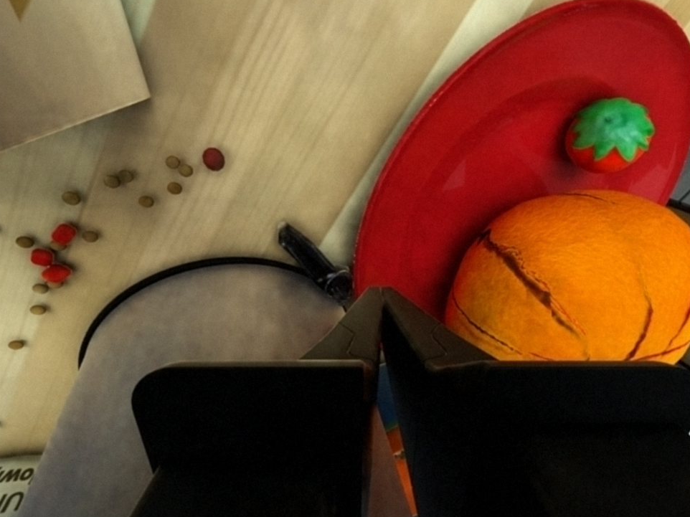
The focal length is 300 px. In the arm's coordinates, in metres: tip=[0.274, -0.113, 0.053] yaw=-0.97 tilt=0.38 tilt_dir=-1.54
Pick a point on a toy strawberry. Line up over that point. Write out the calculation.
Toy strawberry: at (620, 122)
Where the gripper would land: (330, 217)
Gap right in the picture ~ 0.156 m
Gap up in the picture ~ 0.048 m
Picture right, in the arm's axes = (cos(yaw), sin(yaw)) = (cos(-0.97), sin(-0.97)) = (0.565, -0.825)
Picture up, in the arm's axes = (-sin(yaw), cos(yaw)) = (0.825, 0.565)
Move = gap right * picture right + gap up * picture up = 0.156 * (0.565, -0.825) + 0.048 * (0.825, 0.565) = (0.128, -0.102) m
New position = tip + move = (0.274, -0.113) + (0.128, -0.102) = (0.402, -0.215) m
Distance to move = sqrt(0.128**2 + (-0.102)**2) = 0.164 m
Lined up already (within 0.02 m)? 0.164 >= 0.02, so no
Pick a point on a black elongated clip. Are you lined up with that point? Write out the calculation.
Black elongated clip: at (340, 286)
Where the gripper would land: (330, 217)
Gap right in the picture ~ 0.002 m
Gap up in the picture ~ -0.044 m
Picture right, in the arm's axes = (cos(yaw), sin(yaw)) = (cos(-0.97), sin(-0.97)) = (0.565, -0.825)
Picture up, in the arm's axes = (-sin(yaw), cos(yaw)) = (0.825, 0.565)
Move = gap right * picture right + gap up * picture up = 0.002 * (0.565, -0.825) + (-0.044) * (0.825, 0.565) = (-0.035, -0.027) m
New position = tip + move = (0.274, -0.113) + (-0.035, -0.027) = (0.239, -0.140) m
Distance to move = sqrt((-0.035)**2 + (-0.027)**2) = 0.044 m
Lined up (within 0.02 m)? 0.044 >= 0.02, so no
